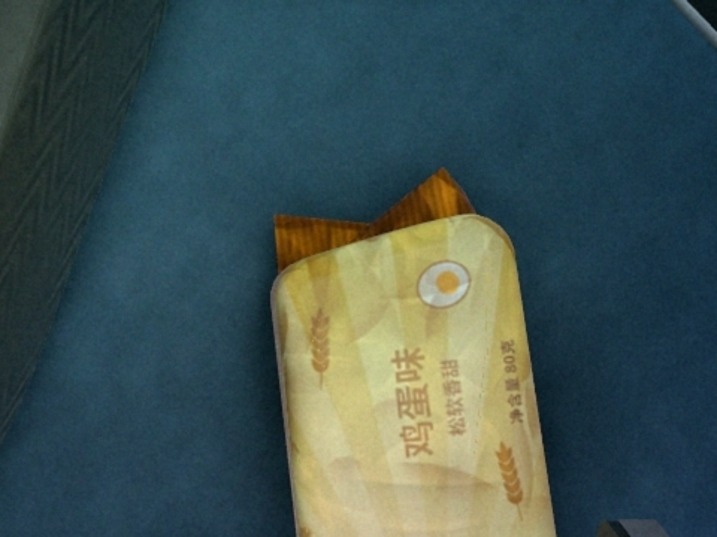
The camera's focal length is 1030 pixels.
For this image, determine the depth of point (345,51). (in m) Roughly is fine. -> 0.28
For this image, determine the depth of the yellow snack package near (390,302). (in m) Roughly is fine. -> 0.24
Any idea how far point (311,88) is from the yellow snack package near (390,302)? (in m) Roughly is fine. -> 0.07
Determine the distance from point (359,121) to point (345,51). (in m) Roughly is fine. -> 0.02
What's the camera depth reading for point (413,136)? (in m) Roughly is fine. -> 0.28
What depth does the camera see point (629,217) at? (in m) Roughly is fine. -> 0.28
